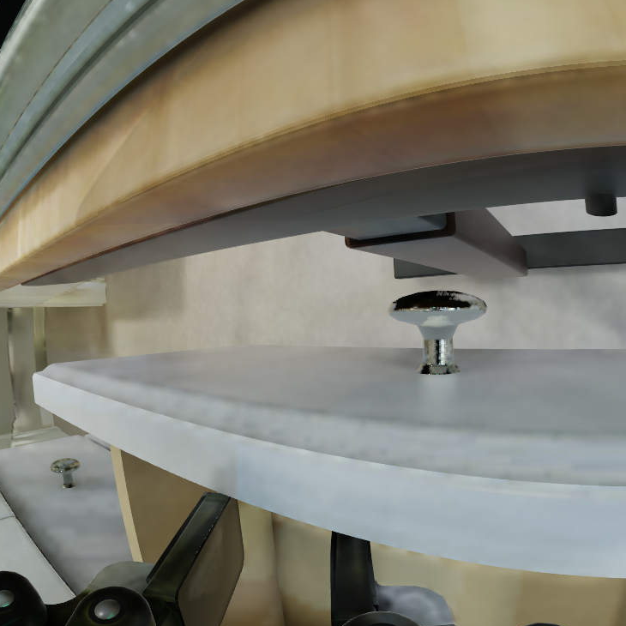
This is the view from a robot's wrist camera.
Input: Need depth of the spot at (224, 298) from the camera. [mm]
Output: about 1348 mm
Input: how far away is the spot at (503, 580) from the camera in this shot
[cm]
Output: about 15 cm
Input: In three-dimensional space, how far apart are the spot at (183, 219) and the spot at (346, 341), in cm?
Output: about 97 cm
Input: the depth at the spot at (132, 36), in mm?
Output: about 76 mm
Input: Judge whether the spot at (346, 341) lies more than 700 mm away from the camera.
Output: yes
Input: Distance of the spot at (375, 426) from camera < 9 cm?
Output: yes
